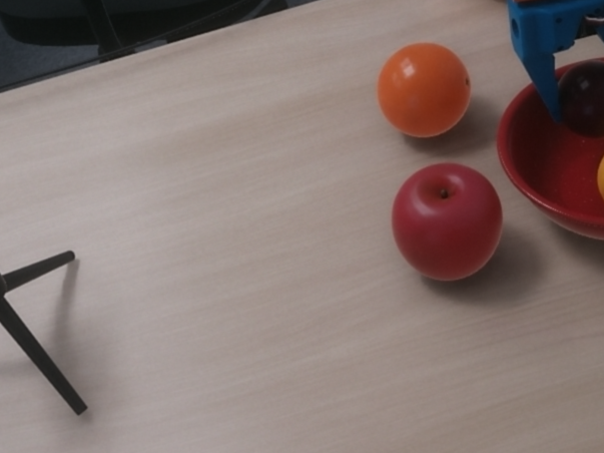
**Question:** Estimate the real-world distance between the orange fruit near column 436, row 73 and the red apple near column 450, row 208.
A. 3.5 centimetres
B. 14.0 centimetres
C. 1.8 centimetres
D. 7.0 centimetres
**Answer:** B.

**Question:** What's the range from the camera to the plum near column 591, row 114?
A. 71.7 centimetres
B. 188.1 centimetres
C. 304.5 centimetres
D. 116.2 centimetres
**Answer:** A.

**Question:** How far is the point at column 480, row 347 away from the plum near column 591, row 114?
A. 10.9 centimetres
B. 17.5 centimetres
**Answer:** B.

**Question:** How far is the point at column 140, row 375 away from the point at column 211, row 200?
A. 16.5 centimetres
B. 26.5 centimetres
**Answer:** A.

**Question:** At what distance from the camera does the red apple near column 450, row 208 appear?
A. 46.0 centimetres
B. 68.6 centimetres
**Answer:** B.

